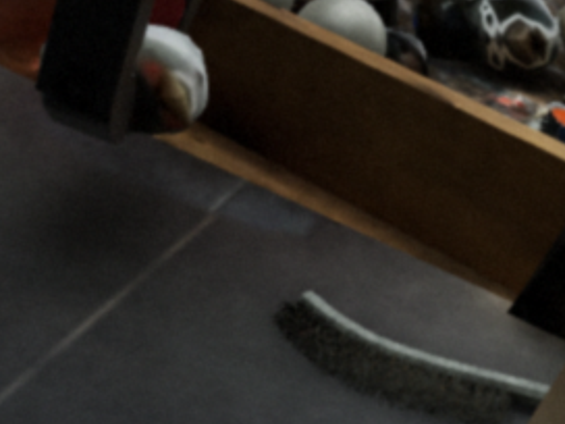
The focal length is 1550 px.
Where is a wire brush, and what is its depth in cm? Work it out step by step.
Location: (325, 325)
Edges: (274, 320), (507, 413)
Span in the image = sqrt((507 - 274)^2 + (413 - 320)^2) = 251 px
True span: about 13.2 cm
Depth = focal length * true span / span in the image = 1550 * 13.2 / 251 = 81.5 cm
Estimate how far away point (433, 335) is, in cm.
84.1
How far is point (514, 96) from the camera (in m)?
1.054
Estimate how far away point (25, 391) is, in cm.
76.3
